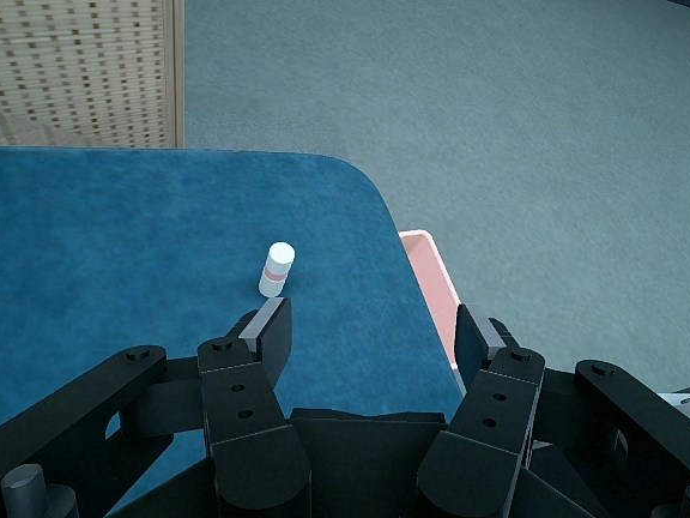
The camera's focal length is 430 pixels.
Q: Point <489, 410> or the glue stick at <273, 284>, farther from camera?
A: glue stick at <273, 284>
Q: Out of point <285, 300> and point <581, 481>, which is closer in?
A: point <285, 300>
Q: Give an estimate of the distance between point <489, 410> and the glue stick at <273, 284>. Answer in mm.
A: 296
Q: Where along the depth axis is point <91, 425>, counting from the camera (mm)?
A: 86
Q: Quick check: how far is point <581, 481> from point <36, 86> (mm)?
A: 1084
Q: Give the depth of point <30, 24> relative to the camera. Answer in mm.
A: 763
